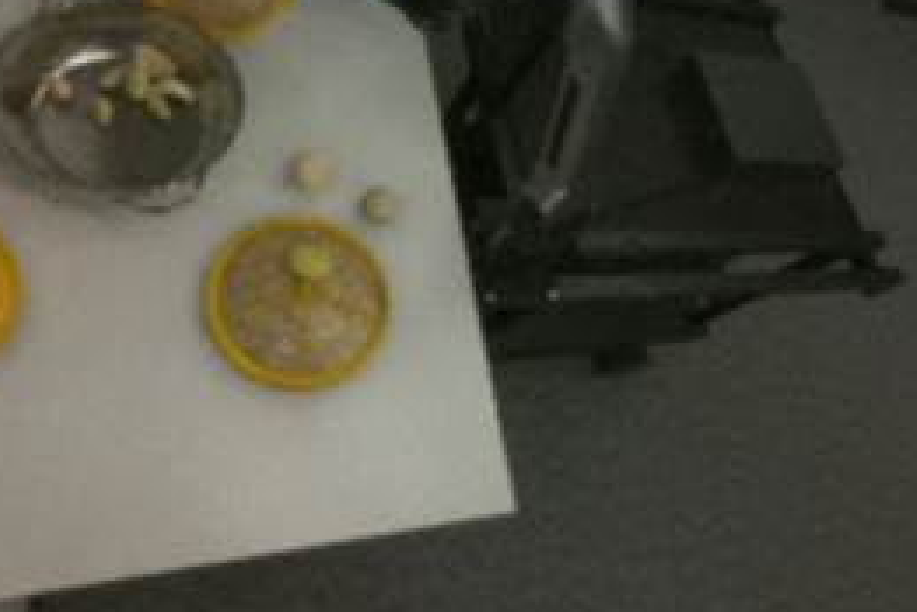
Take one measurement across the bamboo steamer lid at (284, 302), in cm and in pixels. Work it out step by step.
Actual size ≈ 21.6 cm
Edge pixels: (203, 302), (387, 302)
Size in the image = 387 - 203 = 184 px
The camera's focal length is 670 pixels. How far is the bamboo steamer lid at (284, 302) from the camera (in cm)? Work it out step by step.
Depth = focal length * actual size / size in the image = 670 * 21.6 / 184 = 78.7 cm
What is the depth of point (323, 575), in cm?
137.4
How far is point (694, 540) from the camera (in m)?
1.671
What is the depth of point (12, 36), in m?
0.768
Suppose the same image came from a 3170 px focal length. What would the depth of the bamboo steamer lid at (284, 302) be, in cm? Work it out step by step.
Depth = focal length * actual size / size in the image = 3170 * 21.6 / 184 = 372.1 cm
